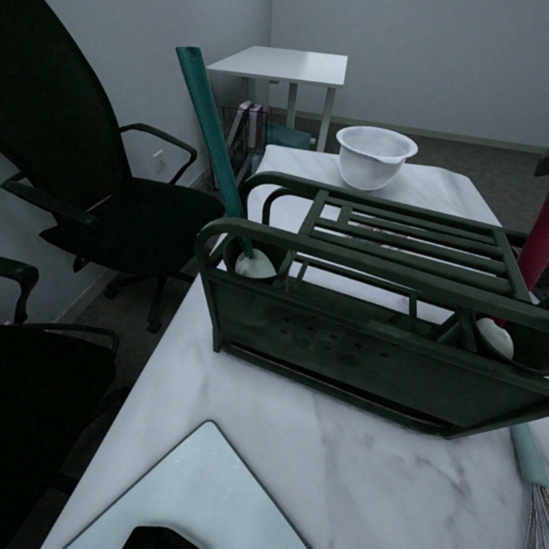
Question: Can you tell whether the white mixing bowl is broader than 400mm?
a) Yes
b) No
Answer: b

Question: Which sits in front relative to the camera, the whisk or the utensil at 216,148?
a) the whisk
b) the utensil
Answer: b

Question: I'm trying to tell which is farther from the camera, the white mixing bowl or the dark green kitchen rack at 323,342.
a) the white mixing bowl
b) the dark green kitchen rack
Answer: a

